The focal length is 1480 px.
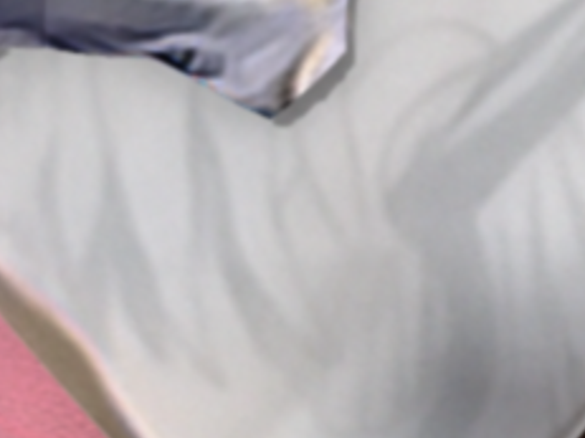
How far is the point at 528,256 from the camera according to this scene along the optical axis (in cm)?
31.3

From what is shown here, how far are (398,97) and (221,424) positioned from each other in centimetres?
7.9

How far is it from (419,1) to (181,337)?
0.086 metres

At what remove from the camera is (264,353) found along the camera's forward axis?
313 mm

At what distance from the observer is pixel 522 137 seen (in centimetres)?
31.0

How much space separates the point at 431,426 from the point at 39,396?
3.79 inches

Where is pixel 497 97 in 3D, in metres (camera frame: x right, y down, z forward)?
(0.043, -0.025, 0.307)

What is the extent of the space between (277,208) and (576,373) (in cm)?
7.3

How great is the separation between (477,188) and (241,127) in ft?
0.167

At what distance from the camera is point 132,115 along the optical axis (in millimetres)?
311

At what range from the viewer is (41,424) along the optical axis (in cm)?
35.1

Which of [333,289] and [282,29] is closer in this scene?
[282,29]

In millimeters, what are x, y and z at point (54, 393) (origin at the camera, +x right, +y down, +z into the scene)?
(-57, 41, 350)

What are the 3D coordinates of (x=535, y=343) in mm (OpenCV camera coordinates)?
(52, 26, 314)

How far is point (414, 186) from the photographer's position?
0.309 meters

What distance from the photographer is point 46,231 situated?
12.47 inches

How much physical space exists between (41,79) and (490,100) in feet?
0.309

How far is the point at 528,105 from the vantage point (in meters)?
0.308

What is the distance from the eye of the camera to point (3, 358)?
1.145ft
